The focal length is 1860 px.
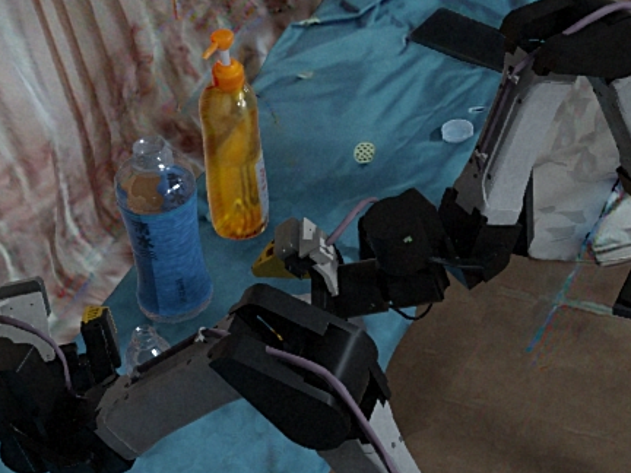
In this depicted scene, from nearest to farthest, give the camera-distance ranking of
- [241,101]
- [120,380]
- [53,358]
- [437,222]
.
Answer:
[120,380] < [53,358] < [437,222] < [241,101]

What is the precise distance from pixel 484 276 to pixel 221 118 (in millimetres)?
399

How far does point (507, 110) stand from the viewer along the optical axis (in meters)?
1.858

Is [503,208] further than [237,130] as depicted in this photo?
No

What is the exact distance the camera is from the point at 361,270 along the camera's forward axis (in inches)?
75.49

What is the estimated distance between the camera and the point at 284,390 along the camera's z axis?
149.1cm

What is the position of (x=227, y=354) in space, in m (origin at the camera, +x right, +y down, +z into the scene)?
(-0.071, 0.094, 1.489)

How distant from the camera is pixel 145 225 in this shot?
204.5 cm

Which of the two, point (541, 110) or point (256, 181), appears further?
point (256, 181)

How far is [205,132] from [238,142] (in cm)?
4.2

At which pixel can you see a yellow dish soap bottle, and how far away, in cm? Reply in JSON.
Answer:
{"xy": [231, 189], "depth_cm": 219.4}

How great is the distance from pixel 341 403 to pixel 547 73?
48.5cm

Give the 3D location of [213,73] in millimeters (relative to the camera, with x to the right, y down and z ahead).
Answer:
(-116, -186, 2128)

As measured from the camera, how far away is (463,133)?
2375 millimetres

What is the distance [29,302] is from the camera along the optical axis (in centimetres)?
173.5

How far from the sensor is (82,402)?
168.0 cm

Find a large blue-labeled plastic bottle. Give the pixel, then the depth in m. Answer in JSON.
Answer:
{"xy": [158, 237], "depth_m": 2.058}

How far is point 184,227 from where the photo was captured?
2.065 meters

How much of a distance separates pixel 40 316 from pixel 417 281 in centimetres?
39.6

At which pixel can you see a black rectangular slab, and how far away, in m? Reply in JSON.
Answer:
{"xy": [437, 28], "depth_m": 2.546}
